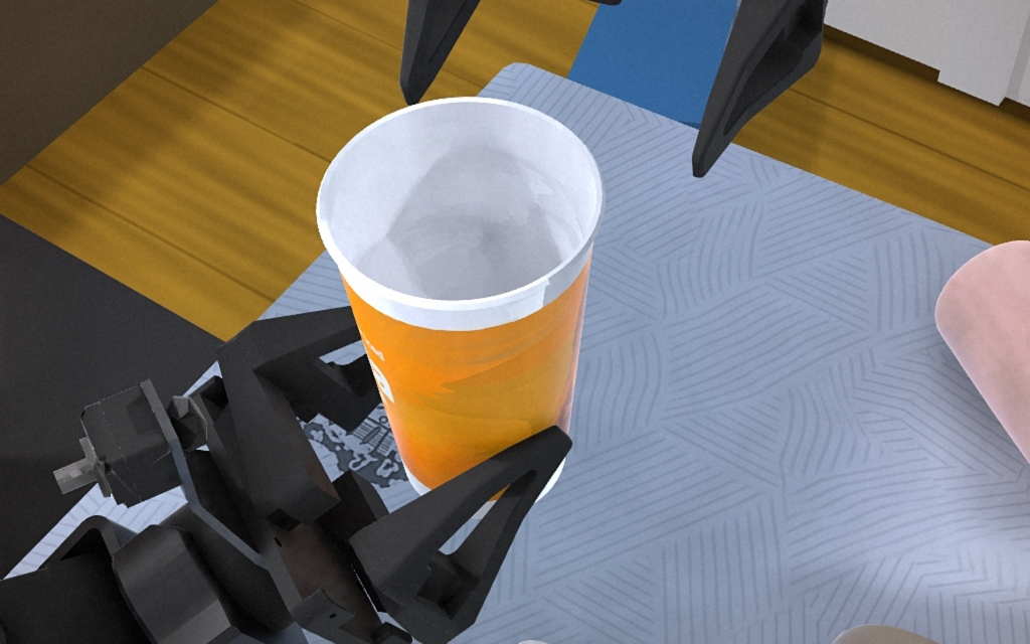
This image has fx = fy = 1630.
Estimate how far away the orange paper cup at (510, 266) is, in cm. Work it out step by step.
Physical size: about 8.0 cm
Edge pixels: (356, 322), (596, 235)
Size in the image = sqrt((596 - 356)^2 + (322 - 235)^2) = 255 px
Depth = focal length * physical size / size in the image = 1630 * 8.0 / 255 = 51.1 cm
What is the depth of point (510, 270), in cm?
56.4
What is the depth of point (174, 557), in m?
0.542
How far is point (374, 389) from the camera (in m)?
0.603
